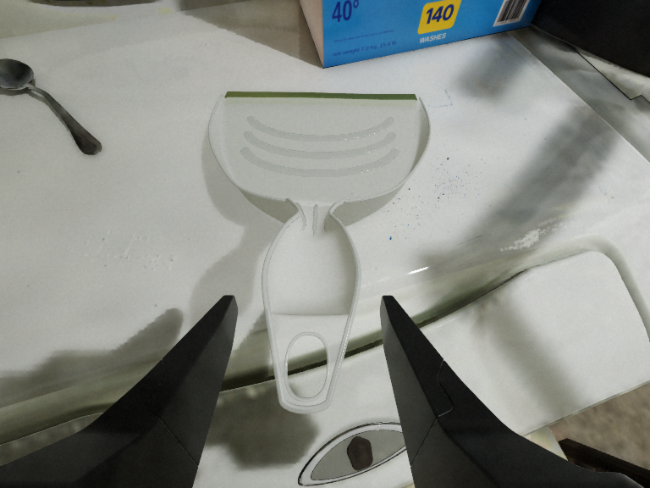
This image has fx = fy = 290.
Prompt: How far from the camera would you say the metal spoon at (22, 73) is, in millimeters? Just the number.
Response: 320

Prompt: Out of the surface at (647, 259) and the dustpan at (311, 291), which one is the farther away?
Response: surface at (647, 259)

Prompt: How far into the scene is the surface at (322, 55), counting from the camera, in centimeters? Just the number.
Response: 32.5

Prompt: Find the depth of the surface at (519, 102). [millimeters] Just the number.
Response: 313

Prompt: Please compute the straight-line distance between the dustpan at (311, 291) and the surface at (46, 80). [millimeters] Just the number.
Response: 411

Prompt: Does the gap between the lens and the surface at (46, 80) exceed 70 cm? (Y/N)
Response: N

